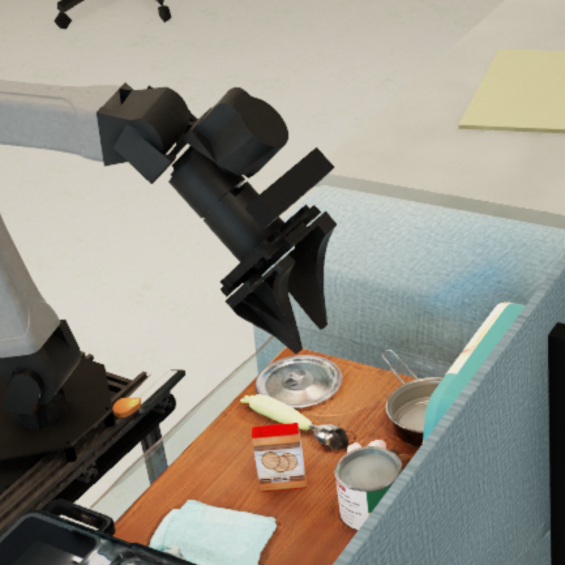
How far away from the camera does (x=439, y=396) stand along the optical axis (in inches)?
49.26

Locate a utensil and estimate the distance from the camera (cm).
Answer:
(329, 437), 143.7 cm

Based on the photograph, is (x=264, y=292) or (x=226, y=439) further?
(x=226, y=439)

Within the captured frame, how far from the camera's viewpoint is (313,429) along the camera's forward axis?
145.5 centimetres

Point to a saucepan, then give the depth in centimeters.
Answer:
[405, 415], 147.3 centimeters

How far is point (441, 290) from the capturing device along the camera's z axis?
156.3 cm

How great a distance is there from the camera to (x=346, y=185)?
75.30 inches

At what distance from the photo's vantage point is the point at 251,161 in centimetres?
120.7

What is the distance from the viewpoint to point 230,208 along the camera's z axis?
4.058ft

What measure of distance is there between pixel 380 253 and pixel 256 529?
0.423 metres

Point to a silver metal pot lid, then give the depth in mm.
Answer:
(296, 372), 1542 mm

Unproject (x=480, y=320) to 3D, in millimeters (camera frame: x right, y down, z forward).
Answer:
(229, 44, 1543)

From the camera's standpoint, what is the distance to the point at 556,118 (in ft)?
6.443

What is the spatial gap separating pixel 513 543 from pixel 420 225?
21.86 inches

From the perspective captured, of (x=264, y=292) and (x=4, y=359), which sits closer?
(x=264, y=292)

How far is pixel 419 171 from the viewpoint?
1889 mm

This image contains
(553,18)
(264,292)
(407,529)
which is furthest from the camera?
(553,18)

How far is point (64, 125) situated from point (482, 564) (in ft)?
1.811

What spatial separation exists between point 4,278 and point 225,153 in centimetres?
32.4

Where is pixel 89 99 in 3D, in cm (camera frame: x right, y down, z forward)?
(-18.1, -17.1, 124.6)
